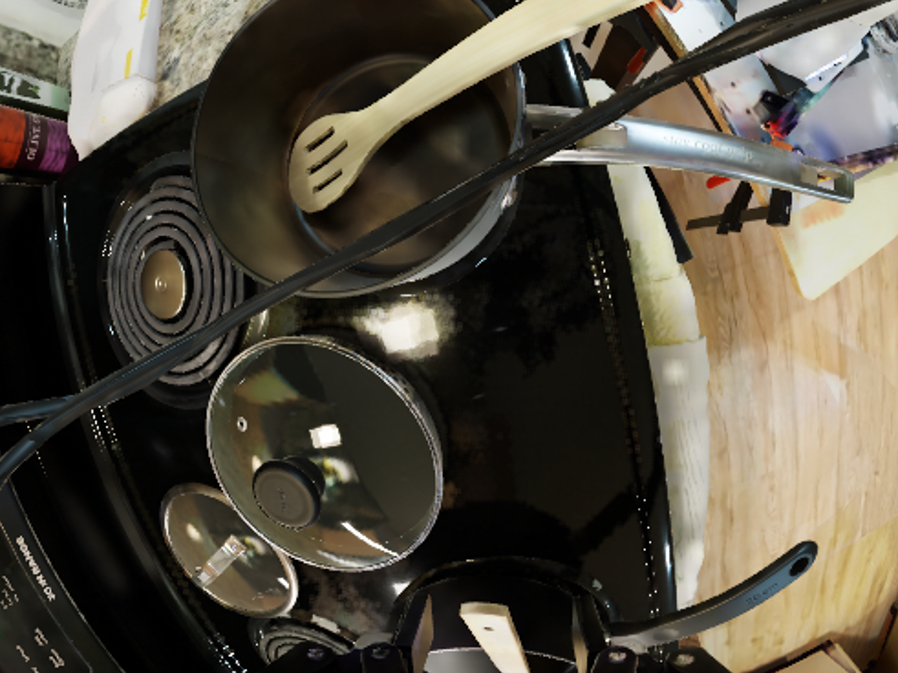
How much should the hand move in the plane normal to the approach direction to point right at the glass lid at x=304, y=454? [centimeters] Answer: left by 14.2, then up by 2.9
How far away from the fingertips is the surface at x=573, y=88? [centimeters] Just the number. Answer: 32.3
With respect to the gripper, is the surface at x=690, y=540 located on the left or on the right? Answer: right
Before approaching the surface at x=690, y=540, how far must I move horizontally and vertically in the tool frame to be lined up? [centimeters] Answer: right by 20.0, then down by 10.5
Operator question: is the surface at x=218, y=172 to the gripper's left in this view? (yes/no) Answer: yes
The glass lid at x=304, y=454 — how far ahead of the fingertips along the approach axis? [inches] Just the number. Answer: 5.3
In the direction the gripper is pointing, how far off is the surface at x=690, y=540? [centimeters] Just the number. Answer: 28.3
